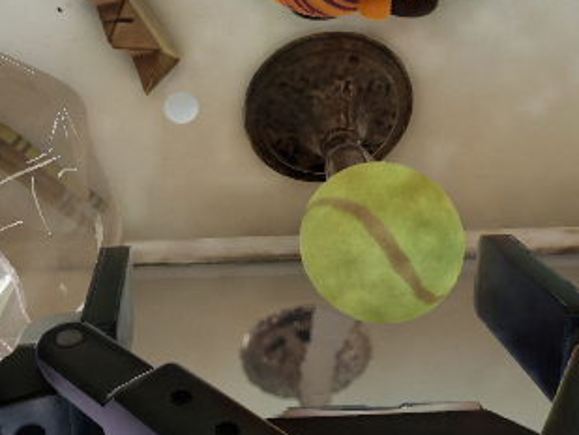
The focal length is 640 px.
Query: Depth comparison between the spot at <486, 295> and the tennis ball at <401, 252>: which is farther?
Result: the tennis ball at <401, 252>
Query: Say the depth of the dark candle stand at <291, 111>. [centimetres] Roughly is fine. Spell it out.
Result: thirty-four centimetres
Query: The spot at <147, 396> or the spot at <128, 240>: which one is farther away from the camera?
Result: the spot at <128, 240>
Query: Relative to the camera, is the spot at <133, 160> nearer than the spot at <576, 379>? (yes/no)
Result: no
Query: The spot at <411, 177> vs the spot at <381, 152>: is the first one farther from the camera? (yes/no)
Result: no
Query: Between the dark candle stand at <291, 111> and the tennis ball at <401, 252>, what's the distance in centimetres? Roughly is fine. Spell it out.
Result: thirteen centimetres
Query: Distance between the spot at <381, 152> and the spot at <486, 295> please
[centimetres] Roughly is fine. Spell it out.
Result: twenty-two centimetres
